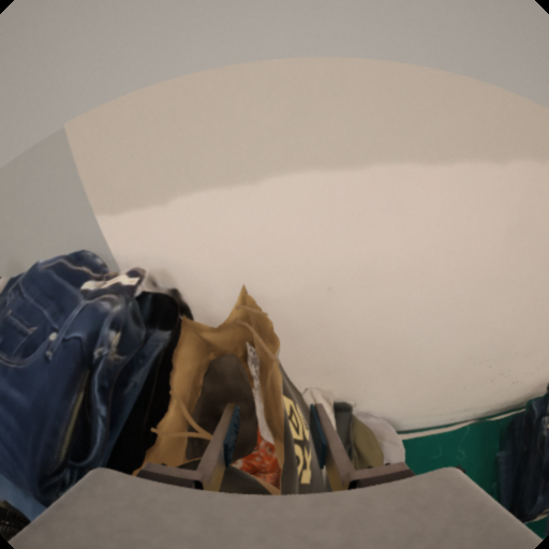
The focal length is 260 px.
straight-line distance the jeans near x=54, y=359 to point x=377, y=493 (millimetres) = 212
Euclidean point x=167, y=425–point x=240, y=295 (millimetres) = 136
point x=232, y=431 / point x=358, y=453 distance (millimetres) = 323
